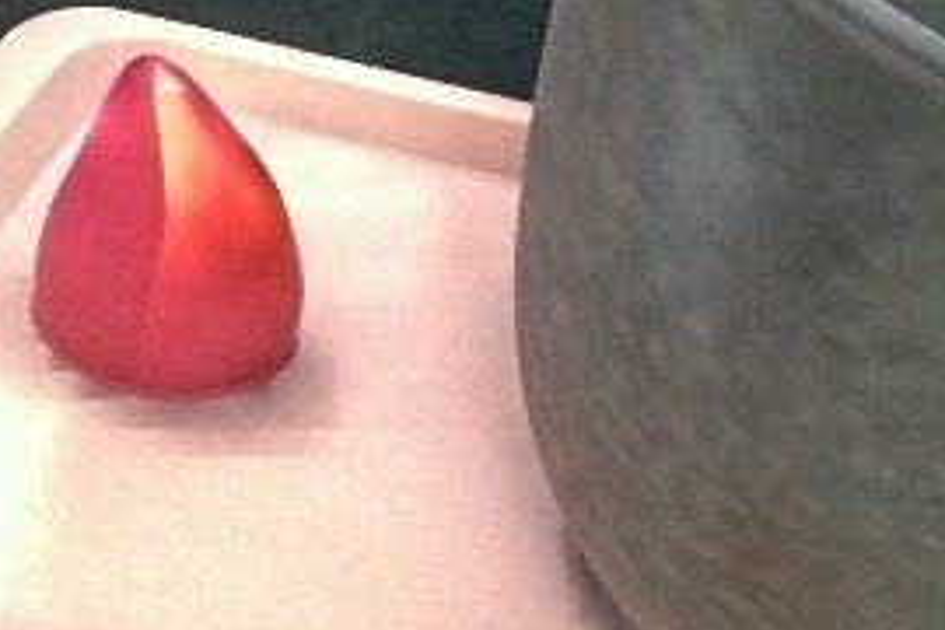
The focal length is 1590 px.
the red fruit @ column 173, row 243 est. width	0.040 m
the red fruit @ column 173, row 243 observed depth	0.218 m
